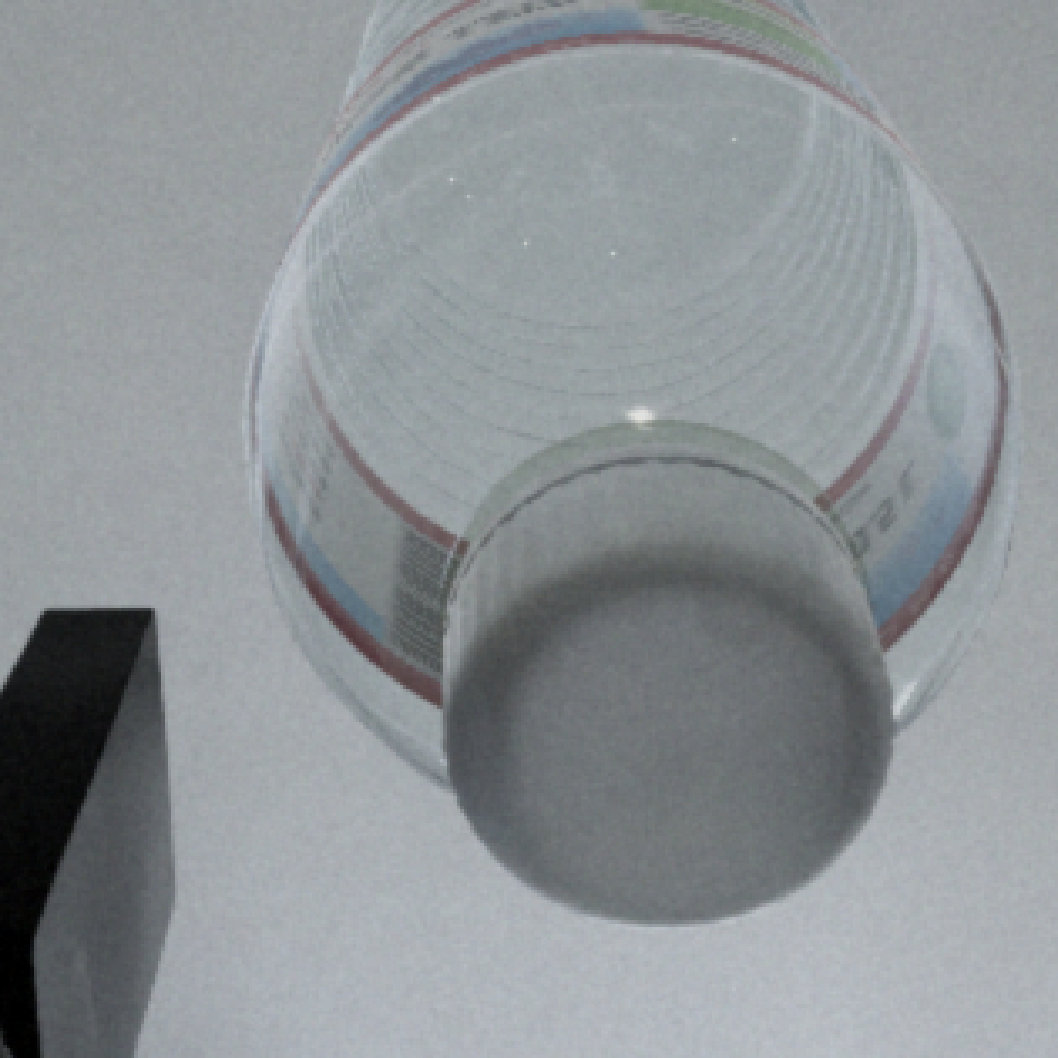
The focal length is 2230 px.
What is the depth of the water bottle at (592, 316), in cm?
17.2
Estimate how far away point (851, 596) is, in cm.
13.7
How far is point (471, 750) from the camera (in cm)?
13.7
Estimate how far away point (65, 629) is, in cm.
13.5
